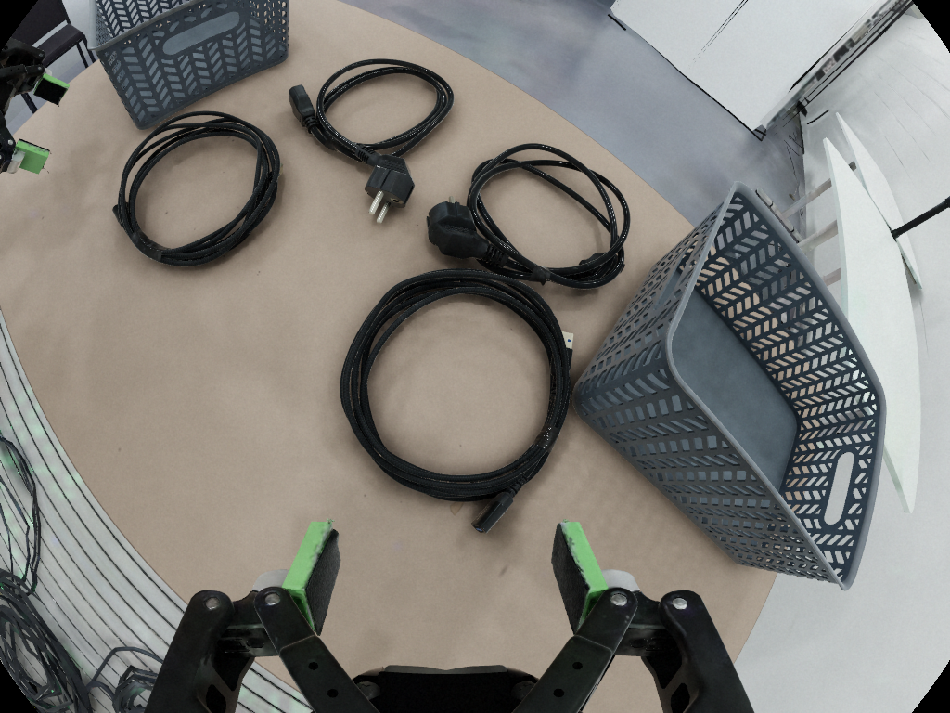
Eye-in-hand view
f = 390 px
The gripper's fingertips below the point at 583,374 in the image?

Yes.

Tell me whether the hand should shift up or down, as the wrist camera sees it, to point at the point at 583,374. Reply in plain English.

In the gripper's camera frame, the direction toward the point at 583,374 is up.

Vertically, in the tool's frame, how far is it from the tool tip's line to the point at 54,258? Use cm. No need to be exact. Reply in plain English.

On the wrist cam picture, the point at 54,258 is away from where the fingers aim, vertically, by 14 centimetres up.

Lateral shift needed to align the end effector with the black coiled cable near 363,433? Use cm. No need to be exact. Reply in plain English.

Centering the tool tip on the black coiled cable near 363,433 calls for a sideways translation of 5 centimetres left.

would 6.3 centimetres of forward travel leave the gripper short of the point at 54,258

yes

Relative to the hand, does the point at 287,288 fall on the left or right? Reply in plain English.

For alignment with the point at 287,288, the direction of travel is left.

